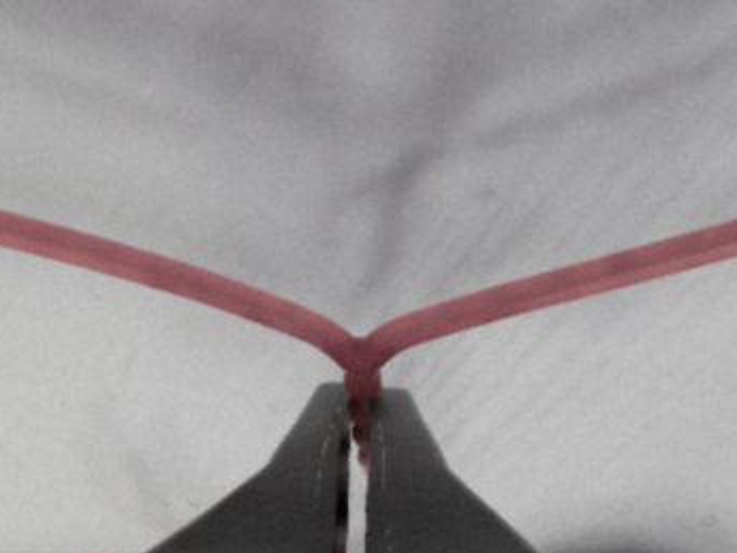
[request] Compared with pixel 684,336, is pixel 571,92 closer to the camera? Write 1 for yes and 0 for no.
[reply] 1
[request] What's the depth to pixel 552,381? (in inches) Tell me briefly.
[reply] Roughly 7.2 inches.
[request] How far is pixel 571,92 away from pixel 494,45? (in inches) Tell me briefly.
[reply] Roughly 0.5 inches in a straight line.
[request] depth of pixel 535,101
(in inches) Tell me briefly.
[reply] Somewhere near 5.3 inches.
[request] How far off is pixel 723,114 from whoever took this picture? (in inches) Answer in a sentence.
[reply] Pixel 723,114 sits about 5.4 inches away.
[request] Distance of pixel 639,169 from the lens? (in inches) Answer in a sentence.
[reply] It's about 5.7 inches away.
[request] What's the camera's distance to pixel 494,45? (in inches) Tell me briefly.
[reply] Roughly 5.1 inches from the viewpoint.
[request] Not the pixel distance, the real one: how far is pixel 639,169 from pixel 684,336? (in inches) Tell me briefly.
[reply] Roughly 1.6 inches.
